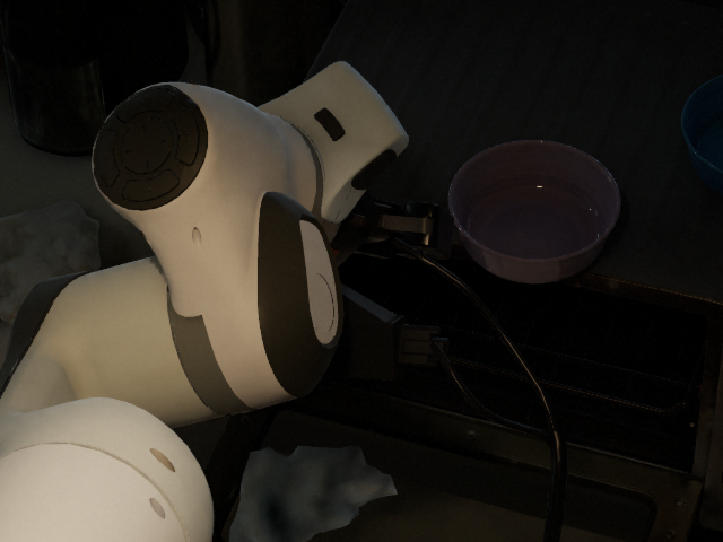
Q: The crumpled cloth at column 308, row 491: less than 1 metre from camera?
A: no
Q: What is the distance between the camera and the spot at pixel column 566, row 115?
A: 1.85 metres
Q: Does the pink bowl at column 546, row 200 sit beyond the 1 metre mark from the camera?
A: yes
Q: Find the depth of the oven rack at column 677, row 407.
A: 1.78 metres
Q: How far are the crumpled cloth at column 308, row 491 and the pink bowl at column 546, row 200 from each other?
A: 0.26 metres
